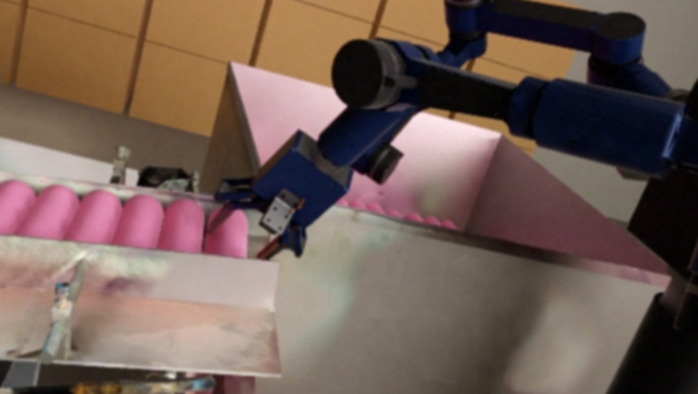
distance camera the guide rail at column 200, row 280 Roughly 34 in
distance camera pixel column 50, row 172 Roughly 57 in
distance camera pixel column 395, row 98 Roughly 29 in
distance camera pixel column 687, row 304 Roughly 22 in
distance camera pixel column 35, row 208 Roughly 37 in
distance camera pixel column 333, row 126 Roughly 32 in
